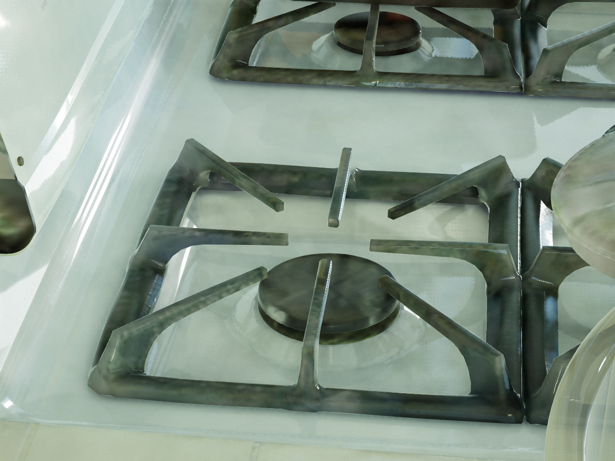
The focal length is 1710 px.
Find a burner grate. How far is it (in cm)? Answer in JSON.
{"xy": [495, 394], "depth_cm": 87.2}
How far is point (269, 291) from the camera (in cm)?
99.3
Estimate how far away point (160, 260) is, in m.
0.993
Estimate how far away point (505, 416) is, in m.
0.866
